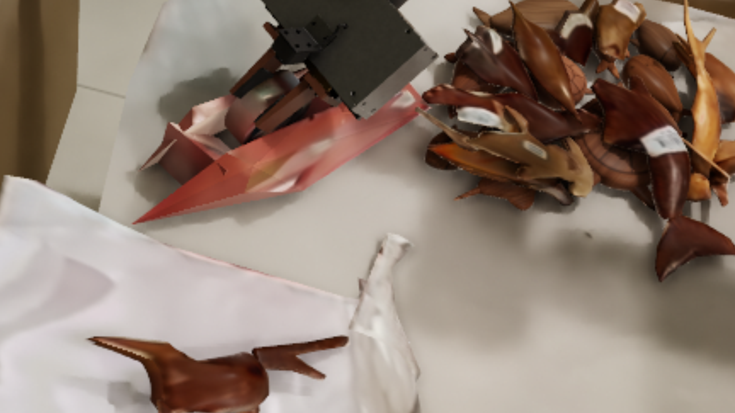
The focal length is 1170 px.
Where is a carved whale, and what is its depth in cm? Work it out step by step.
Pixel: (669, 157)
Opposite edges: (626, 88), (695, 257)
Span in pixels = sqrt((695 - 626)^2 + (257 - 88)^2) = 183 px
Physical span: about 17.4 cm
Depth = focal length * physical span / span in pixels = 1170 * 17.4 / 183 = 111.2 cm
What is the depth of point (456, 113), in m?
1.149
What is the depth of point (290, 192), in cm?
110.0
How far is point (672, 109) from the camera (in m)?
1.187
